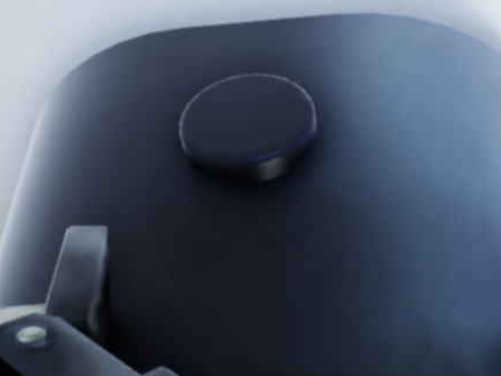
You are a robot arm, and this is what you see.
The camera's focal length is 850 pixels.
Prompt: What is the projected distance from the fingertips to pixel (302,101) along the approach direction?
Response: about 0.023 meters

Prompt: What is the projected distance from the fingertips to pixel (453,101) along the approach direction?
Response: about 0.032 meters

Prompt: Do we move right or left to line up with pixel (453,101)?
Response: right

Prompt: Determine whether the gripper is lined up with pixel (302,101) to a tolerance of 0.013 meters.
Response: no

